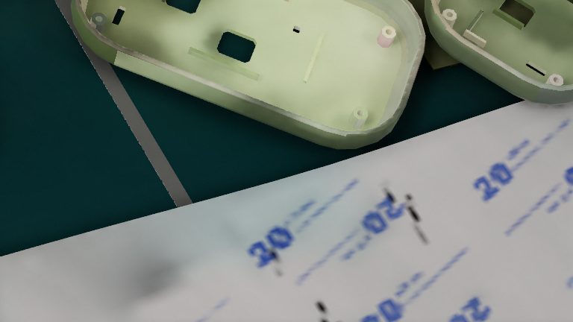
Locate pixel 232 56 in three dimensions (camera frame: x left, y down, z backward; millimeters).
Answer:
(15, -30, -532)

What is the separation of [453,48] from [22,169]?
0.421 feet

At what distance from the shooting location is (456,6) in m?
0.551

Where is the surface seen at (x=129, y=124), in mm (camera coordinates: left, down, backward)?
(43, -10, -512)

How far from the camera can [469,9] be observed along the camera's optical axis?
1.808ft

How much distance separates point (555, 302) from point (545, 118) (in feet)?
0.192

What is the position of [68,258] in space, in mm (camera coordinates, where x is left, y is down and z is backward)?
(56, 25, -480)

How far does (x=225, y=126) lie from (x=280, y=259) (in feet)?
0.151

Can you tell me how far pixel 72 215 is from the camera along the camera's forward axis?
1.624 ft

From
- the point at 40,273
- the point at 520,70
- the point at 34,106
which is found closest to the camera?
the point at 40,273

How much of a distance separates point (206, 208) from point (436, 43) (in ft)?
0.311

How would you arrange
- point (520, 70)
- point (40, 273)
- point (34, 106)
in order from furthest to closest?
1. point (520, 70)
2. point (34, 106)
3. point (40, 273)

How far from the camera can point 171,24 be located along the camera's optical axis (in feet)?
1.738

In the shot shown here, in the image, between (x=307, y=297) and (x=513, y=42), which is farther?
(x=513, y=42)

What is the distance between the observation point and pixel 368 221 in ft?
1.662

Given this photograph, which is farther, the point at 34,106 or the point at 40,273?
the point at 34,106

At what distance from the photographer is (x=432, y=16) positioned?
1.764 feet

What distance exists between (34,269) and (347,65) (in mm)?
115

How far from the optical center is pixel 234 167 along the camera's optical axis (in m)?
0.514

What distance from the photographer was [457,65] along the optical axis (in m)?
0.548

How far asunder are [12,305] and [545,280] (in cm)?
14.5

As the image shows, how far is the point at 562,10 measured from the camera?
558 millimetres
